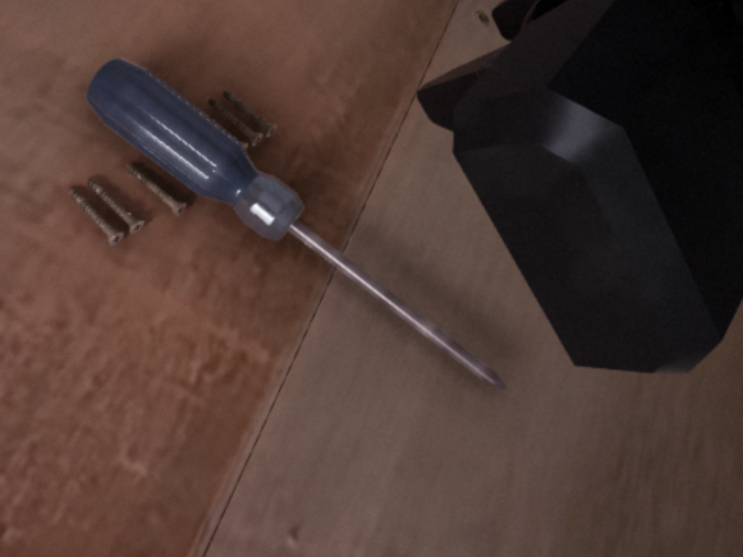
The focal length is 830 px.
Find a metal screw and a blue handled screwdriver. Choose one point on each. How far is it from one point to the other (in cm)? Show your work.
Metal screw: at (105, 197), depth ≈ 32.7 cm
Blue handled screwdriver: at (274, 213), depth ≈ 32.5 cm
Difference in the image plane ≈ 6.7 cm
Depth difference = 32.7 - 32.5 = 0.2 cm
Straight-line distance = √(difference in the image plane² + depth difference²) = √(6.7² + 0.2²) = 6.7 cm
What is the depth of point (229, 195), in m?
0.329
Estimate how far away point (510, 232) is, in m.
0.143
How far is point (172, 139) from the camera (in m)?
0.324
